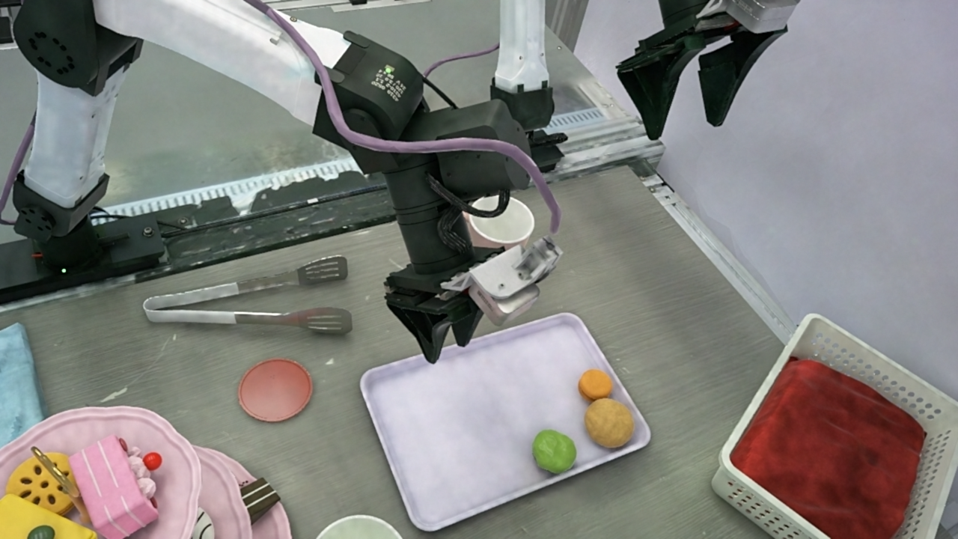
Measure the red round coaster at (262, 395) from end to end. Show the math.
Real span ≈ 8.2 cm
Endpoints: (238, 390), (312, 390)
Apparent span = 312 − 238 = 74 px
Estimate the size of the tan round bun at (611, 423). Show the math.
Real span ≈ 6.0 cm
Endpoints: (586, 411), (632, 434)
Apparent span = √((632 − 586)² + (434 − 411)²) = 51 px
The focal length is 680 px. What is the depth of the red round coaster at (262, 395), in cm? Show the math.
Distance = focal length × real span ÷ apparent span = 680 × 8.2 ÷ 74 = 75.4 cm
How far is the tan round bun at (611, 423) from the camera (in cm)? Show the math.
Distance = focal length × real span ÷ apparent span = 680 × 6.0 ÷ 51 = 80.0 cm
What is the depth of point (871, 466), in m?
0.782
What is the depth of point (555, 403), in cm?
82.9
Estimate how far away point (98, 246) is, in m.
0.831
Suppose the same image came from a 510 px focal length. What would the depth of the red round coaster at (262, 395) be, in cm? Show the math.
Distance = focal length × real span ÷ apparent span = 510 × 8.2 ÷ 74 = 56.5 cm
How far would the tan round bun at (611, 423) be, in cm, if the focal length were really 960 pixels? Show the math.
Distance = focal length × real span ÷ apparent span = 960 × 6.0 ÷ 51 = 112.9 cm
